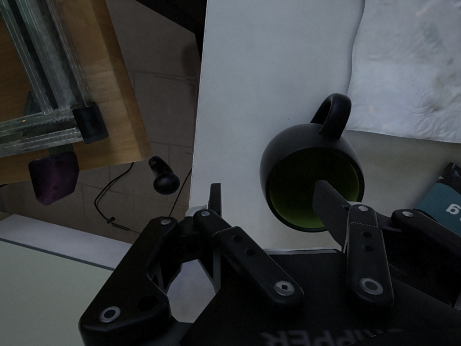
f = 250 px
Along the approach axis only, how far from the fingertips to the spot at 216,3? Don't use digits.
Eighteen centimetres.
In the left-right direction, how far is the spot at 391,139 from the fingers? Don't use digits.
Right eighteen centimetres.
Could you estimate how far the spot at 391,139 is from the camera? Don't use digits.
Thirty-one centimetres.
To center the gripper on the spot at 216,3, go left or right?
Left.
Please say distance from gripper finger tip until the spot at 422,66. Don't use digits.
Twenty-five centimetres.
Where does the spot at 216,3 lie vertically with respect to the gripper's line of approach, according to the wrist camera? Don't use digits.
Up fifteen centimetres.
